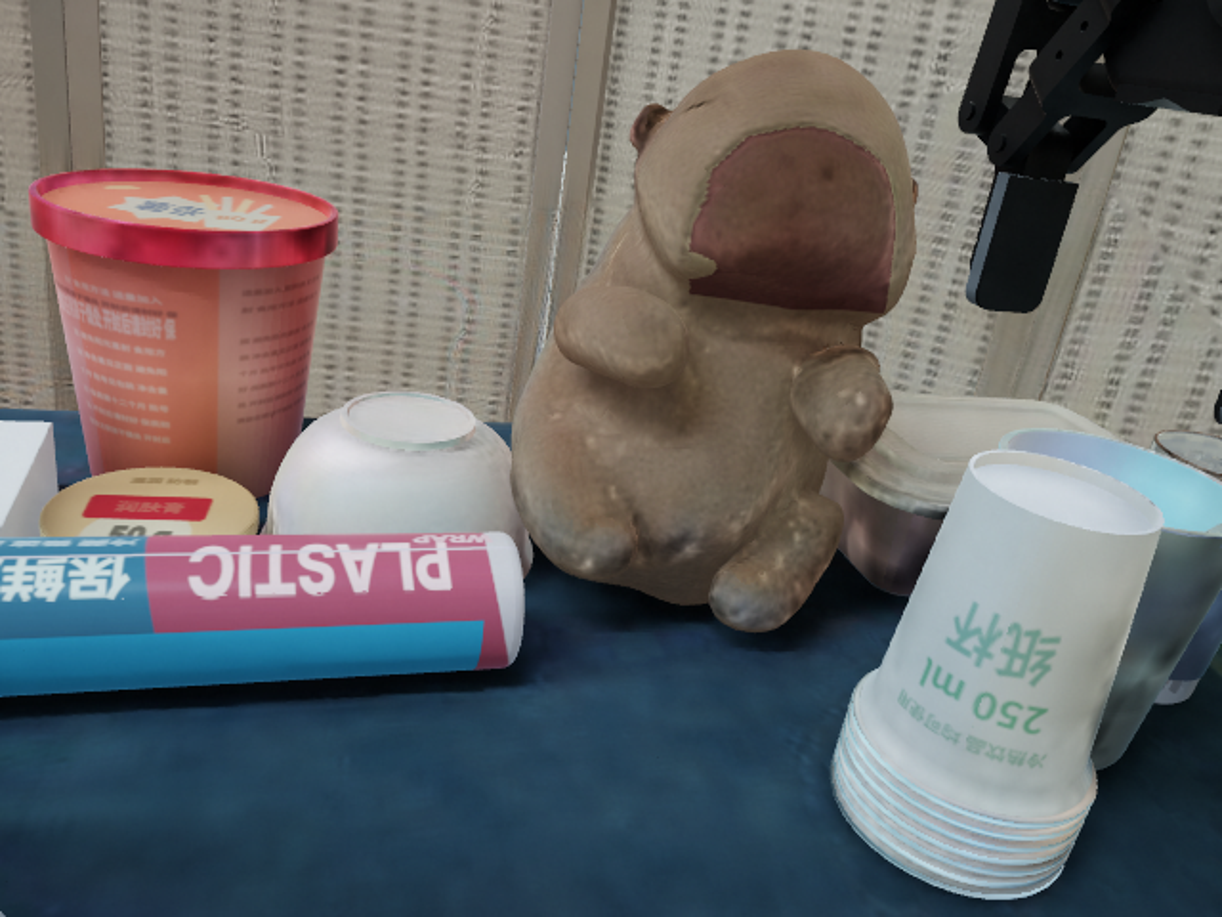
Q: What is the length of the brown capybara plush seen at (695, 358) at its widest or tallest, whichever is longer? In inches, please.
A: 7.8
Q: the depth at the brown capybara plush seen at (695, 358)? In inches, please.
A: 13.5
